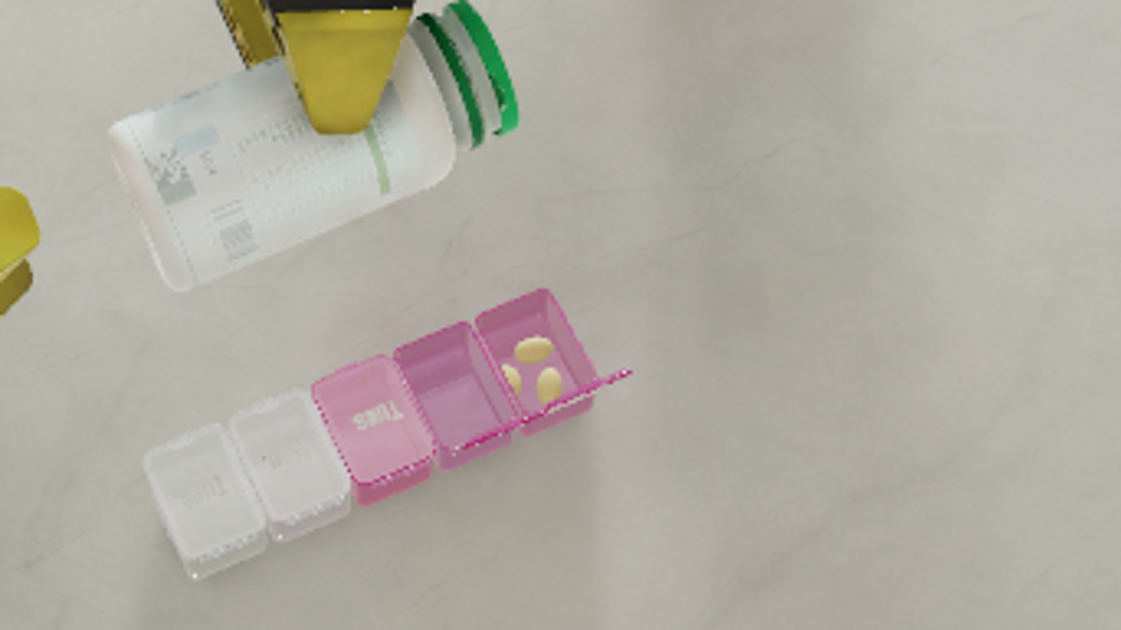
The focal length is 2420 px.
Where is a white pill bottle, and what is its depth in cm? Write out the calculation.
Pixel: (270, 175)
Opposite edges: (135, 213), (501, 58)
Span in the image = √((501 − 135)² + (213 − 58)²) = 397 px
Actual span ≈ 10.7 cm
Distance from the camera = focal length × actual span ÷ span in the image = 2420 × 10.7 ÷ 397 = 65.2 cm
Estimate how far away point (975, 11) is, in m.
0.85
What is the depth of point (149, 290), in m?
0.81
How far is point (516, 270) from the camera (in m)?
0.81
